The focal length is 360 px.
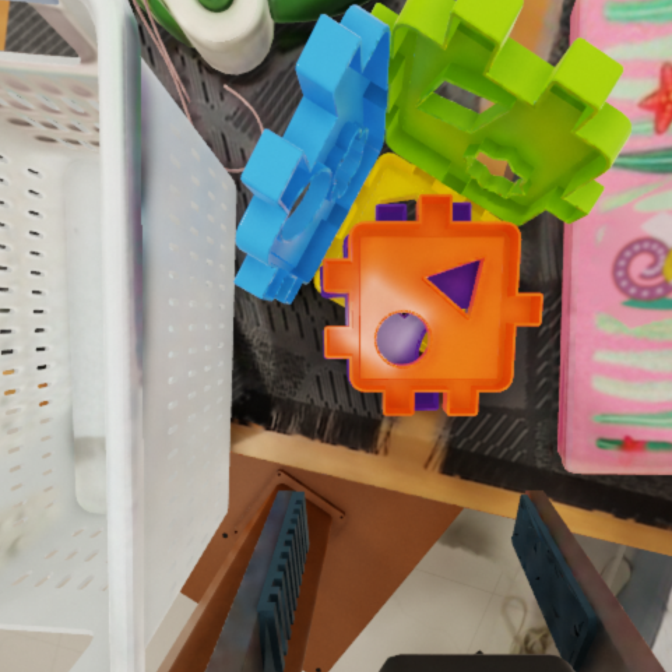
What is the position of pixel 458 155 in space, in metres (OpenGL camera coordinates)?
(0.071, 0.099, -0.203)

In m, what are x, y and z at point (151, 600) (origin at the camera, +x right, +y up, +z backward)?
(-0.080, -0.119, -0.159)

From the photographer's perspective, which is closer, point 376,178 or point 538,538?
point 538,538

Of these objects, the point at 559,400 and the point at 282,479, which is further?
the point at 282,479

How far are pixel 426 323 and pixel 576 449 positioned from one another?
0.128 metres

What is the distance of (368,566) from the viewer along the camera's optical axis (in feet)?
2.384

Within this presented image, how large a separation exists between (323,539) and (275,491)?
133 mm

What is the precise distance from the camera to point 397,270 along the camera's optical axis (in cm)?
20.8

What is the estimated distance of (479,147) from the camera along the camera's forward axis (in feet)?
0.575

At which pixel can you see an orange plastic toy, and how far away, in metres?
[396, 261], 0.208 metres

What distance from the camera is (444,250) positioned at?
0.204m

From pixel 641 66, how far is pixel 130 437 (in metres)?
0.306

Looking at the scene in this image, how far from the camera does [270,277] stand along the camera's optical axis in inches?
6.19

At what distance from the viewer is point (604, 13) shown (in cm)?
19.7

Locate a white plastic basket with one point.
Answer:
[112, 196]

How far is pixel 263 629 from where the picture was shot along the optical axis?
79 mm

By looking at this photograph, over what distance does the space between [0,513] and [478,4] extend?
324 millimetres

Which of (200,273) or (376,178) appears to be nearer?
(200,273)

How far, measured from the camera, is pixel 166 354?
0.547 ft
